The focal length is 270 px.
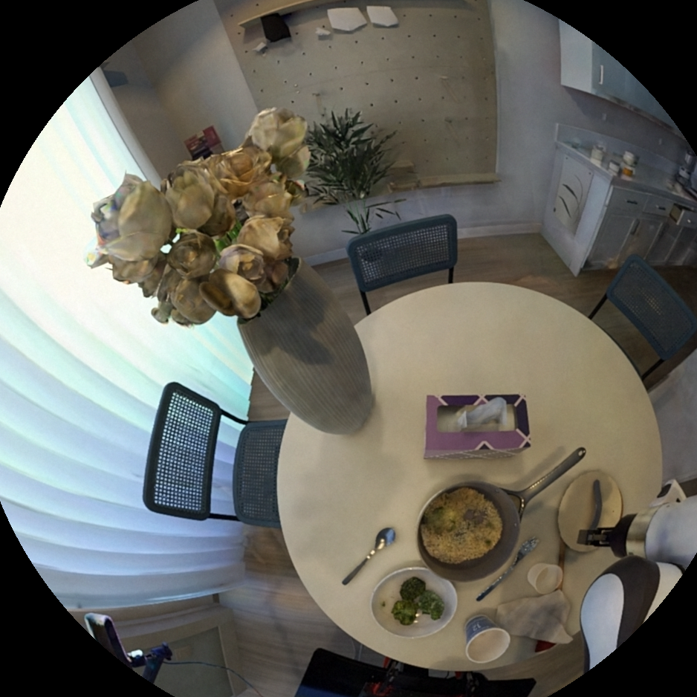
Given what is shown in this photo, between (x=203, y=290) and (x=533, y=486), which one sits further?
(x=533, y=486)

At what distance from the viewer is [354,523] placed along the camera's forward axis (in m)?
0.52

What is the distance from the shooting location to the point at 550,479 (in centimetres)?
36.5

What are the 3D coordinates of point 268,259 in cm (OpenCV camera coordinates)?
(-7.1, -7.8, 22.2)

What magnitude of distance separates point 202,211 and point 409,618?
2.370 ft

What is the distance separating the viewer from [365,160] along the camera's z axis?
1.33 m

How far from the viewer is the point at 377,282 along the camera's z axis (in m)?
1.10

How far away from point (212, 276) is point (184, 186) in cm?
7.2

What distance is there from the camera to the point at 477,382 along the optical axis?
63.5 centimetres

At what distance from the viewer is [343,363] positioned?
16.45 inches

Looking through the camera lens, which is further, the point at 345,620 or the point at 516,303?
the point at 516,303

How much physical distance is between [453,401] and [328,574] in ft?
1.62

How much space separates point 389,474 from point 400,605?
318mm

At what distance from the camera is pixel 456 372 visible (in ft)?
2.18

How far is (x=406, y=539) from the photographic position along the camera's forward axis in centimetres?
47.8

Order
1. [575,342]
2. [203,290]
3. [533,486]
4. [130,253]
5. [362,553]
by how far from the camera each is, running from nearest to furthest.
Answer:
[130,253] < [203,290] < [533,486] < [362,553] < [575,342]

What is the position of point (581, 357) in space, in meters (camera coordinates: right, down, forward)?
(0.683, 0.021, 0.579)

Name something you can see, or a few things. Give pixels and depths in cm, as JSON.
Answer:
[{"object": "tall gray ribbed vase", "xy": [307, 357], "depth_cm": 35.0}, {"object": "gray pot", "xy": [482, 523], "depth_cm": 44.0}, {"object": "dried flowers", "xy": [134, 215], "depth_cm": 11.2}, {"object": "chair", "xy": [614, 281], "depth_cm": 73.3}, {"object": "crumpled napkin", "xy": [513, 612], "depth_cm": 30.0}]
